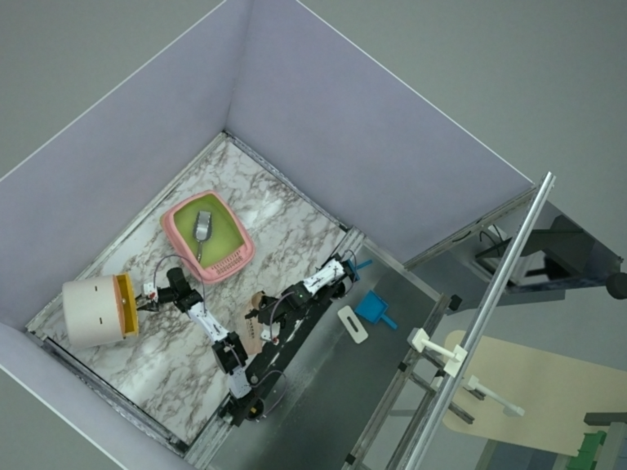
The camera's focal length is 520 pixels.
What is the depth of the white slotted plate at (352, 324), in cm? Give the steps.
Actual span ≈ 16.5 cm
Opposite edges: (342, 308), (363, 340)
Apparent span = √((363 − 342)² + (340 − 308)²) = 38 px
Depth = focal length × actual span ÷ apparent span = 520 × 16.5 ÷ 38 = 225.8 cm
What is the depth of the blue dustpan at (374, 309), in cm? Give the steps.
Actual span ≈ 19.0 cm
Opposite edges: (362, 300), (397, 327)
Apparent span = √((397 − 362)² + (327 − 300)²) = 44 px
Depth = focal length × actual span ÷ apparent span = 520 × 19.0 ÷ 44 = 224.5 cm
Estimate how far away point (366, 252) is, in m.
2.41
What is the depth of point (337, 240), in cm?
238.8
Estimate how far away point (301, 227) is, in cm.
235.9
